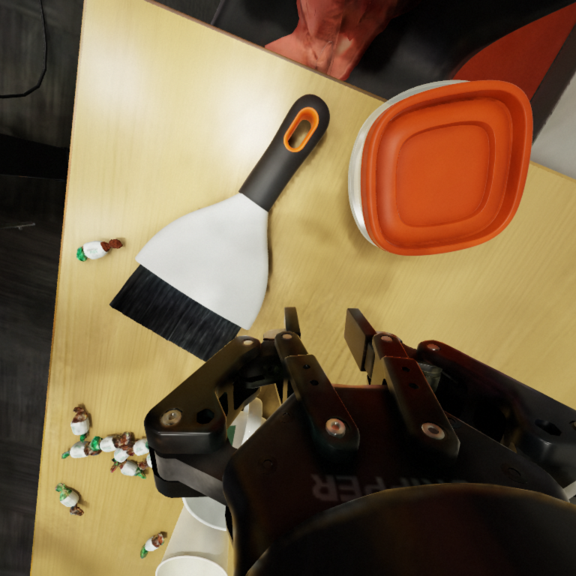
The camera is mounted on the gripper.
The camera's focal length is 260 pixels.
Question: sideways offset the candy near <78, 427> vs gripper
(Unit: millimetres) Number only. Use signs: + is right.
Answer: -300

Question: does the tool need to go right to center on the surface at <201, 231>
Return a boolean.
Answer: false

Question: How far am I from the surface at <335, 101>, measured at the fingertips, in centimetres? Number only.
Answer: 21.5

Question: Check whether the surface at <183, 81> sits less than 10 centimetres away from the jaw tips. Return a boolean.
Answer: false

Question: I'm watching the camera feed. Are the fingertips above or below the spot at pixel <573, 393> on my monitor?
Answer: above

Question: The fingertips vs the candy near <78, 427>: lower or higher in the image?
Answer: higher

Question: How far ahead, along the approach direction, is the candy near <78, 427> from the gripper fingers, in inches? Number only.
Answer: 4.7

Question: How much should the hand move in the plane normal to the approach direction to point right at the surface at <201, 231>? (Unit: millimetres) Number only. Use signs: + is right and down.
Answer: [-105, -44]

